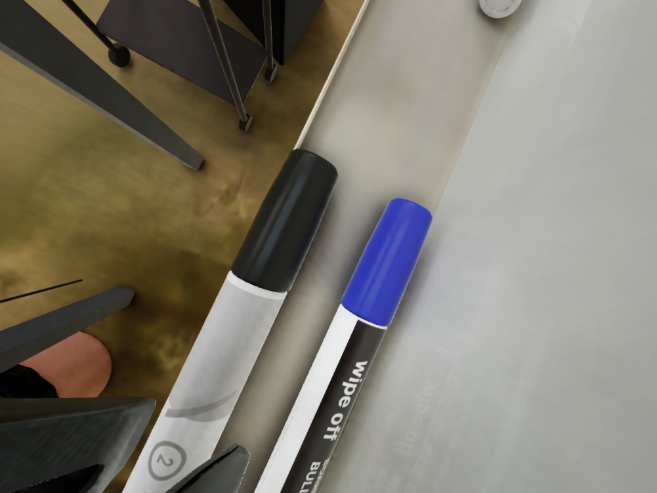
(1) The surface at (10, 302) — depth? Tell me briefly.
Solution: Somewhere near 31.4 inches.
(2) Judging by depth only, is the trolley at (165, 39) nearer to the viewer than the blue marker at (287, 473)?
Solution: Nope
(3) So is the surface at (33, 162) further from the camera than 10 inches, would you say?
Solution: Yep
(4) Which is nearest the camera out of the surface at (384, 52) and the surface at (531, 138)? Tell me briefly.
Solution: The surface at (531, 138), I think.
(5) Let me know the depth of the surface at (489, 430). Tell me briefly.
Solution: About 1.9 inches.
(6) distance from camera to the surface at (324, 418)? Tell me briefly.
Solution: Roughly 3.1 inches from the viewpoint.
